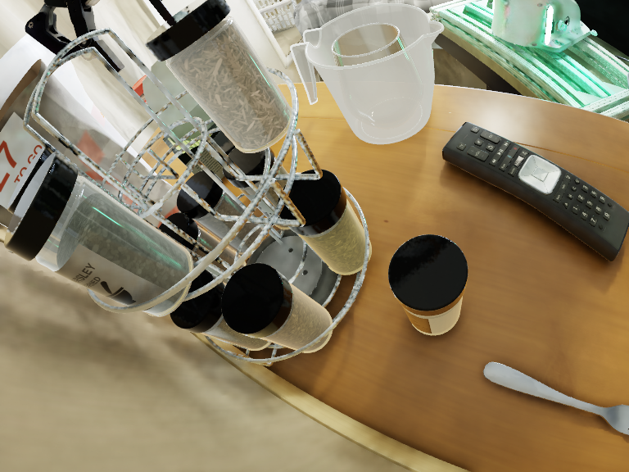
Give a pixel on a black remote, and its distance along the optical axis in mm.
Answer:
(576, 217), 188 mm

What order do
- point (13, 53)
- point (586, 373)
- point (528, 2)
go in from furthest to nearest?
point (528, 2)
point (13, 53)
point (586, 373)

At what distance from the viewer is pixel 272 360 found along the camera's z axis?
219mm

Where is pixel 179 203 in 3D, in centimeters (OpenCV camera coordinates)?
(-11.8, -2.8, 25.6)

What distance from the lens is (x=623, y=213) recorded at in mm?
168

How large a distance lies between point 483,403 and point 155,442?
0.697ft

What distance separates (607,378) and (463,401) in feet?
0.403

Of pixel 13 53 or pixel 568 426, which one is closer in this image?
pixel 568 426

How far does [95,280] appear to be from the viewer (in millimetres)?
107

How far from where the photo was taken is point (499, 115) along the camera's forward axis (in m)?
0.291

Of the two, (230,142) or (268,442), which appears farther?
(230,142)

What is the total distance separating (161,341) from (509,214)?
0.989 feet

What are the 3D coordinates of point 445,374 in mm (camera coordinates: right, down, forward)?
(100, 105, 206)

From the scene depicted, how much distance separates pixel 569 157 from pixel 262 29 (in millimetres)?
1720

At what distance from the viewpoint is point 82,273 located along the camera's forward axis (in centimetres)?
10.1

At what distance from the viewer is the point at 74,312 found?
0.469 feet

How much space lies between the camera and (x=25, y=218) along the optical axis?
7.5cm

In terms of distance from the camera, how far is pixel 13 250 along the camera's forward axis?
78mm

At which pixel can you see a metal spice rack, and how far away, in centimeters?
(309, 275), 28.4 centimeters

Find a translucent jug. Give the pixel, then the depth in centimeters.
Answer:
(370, 92), 25.4 centimeters
